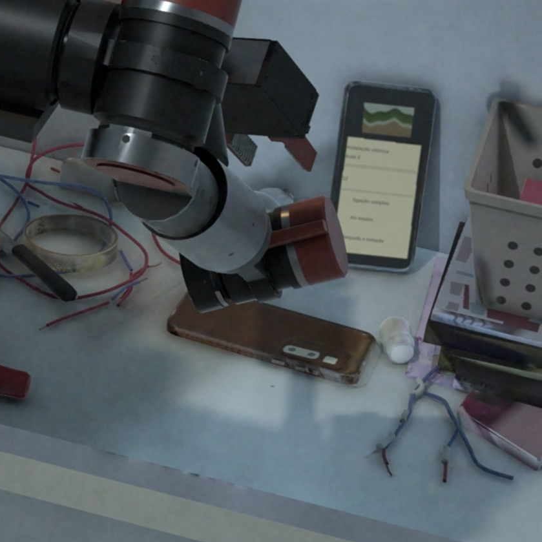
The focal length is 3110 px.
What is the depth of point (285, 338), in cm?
263.6
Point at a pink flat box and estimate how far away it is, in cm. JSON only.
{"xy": [507, 415], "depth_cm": 257.5}
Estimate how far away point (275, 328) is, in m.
2.649
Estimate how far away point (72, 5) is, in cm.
199.3
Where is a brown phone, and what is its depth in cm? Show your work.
Location: (321, 346)
Edge pixels: (175, 306), (368, 361)
Apparent size = √((368 - 175)² + (361 - 306)²) = 201 px
Actual size ≈ 17.2 cm
Distance from the camera = focal length · actual size / apparent size = 3110 · 17.2 / 201 = 266.1 cm
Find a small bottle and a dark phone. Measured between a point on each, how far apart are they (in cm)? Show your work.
Small bottle: at (396, 349), depth ≈ 263.2 cm
Dark phone: at (383, 162), depth ≈ 275.3 cm
Gap across the image ≈ 16.8 cm
Depth gap = 275.3 - 263.2 = 12.1 cm
Distance = √(gap across the image² + depth gap²) = √(16.8² + 12.1²) = 20.7 cm
